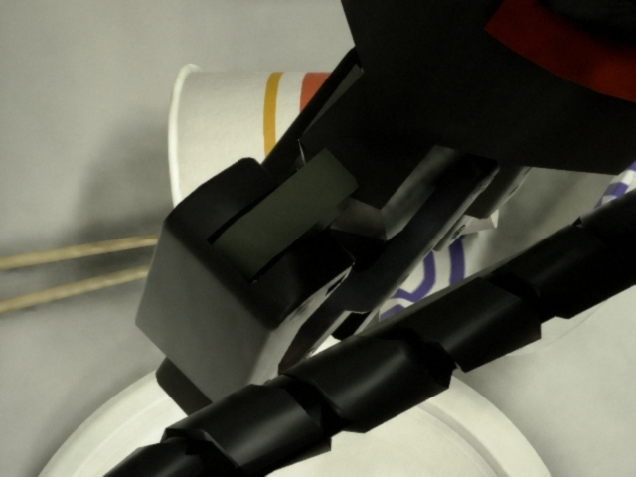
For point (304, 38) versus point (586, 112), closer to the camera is point (586, 112).
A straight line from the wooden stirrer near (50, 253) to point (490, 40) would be 21.1 inches long.
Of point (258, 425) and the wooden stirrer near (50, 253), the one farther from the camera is the wooden stirrer near (50, 253).
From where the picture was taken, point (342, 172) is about 14.5 inches away.
